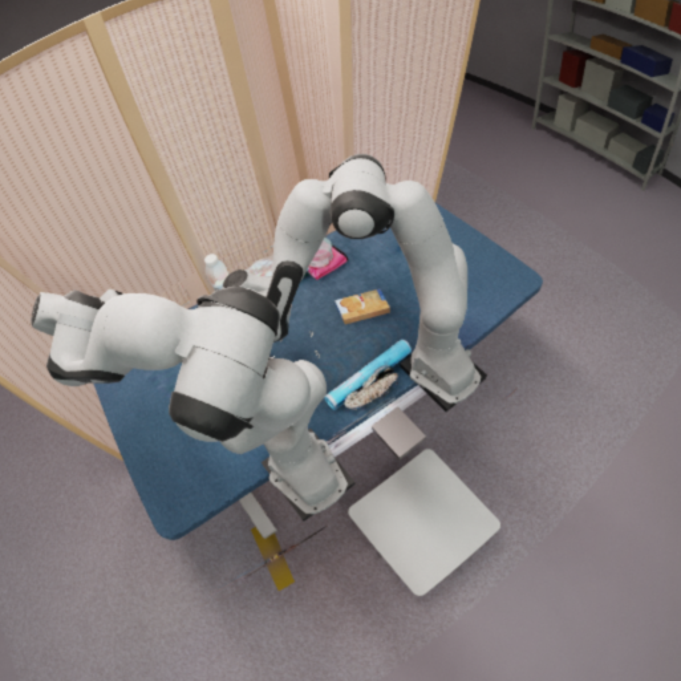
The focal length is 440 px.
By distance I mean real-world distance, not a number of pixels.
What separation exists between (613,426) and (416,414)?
3.339ft

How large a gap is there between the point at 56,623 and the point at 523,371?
267.0 centimetres

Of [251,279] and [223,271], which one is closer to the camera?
[251,279]

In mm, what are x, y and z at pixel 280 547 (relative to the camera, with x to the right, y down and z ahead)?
(-253, 885, 1734)

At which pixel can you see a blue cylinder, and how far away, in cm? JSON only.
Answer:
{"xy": [340, 396], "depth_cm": 123.8}

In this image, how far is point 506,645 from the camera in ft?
4.551

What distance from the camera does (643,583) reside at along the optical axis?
141.8 centimetres

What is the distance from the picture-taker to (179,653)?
1.460 metres

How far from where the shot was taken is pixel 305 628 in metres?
1.520

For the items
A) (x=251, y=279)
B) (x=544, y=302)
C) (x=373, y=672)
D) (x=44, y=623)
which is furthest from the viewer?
(x=544, y=302)

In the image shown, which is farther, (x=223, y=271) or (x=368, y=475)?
(x=368, y=475)

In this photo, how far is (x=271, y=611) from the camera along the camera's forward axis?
1.570m

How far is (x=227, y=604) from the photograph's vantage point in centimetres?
159.3

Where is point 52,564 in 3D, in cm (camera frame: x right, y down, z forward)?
(-144.2, 113.4, 168.9)

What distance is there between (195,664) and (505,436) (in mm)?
1718

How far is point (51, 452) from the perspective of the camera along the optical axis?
6.790 ft

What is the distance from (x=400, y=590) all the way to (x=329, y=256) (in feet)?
4.406

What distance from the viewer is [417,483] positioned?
65.55 inches
